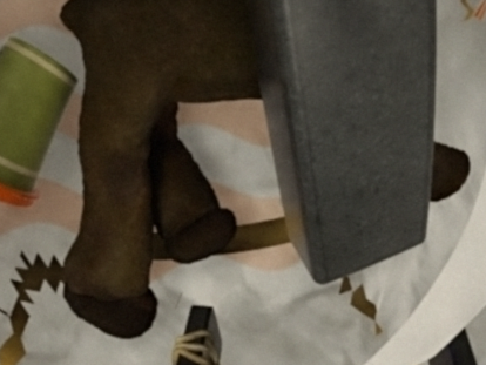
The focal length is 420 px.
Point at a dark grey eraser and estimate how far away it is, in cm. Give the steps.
Location: (375, 114)
Opposite edges: (262, 104), (436, 77)
Size in pixels = √((436 − 262)² + (104 − 77)²) = 176 px
Real size ≈ 5.4 cm
Depth = focal length × real size / size in pixels = 420 × 5.4 / 176 = 12.9 cm
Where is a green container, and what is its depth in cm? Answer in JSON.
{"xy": [12, 141], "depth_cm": 12.3}
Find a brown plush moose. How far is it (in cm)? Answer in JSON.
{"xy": [162, 53], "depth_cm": 12.0}
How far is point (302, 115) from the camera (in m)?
0.111
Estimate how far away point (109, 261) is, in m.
0.125
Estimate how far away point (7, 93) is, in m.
0.121
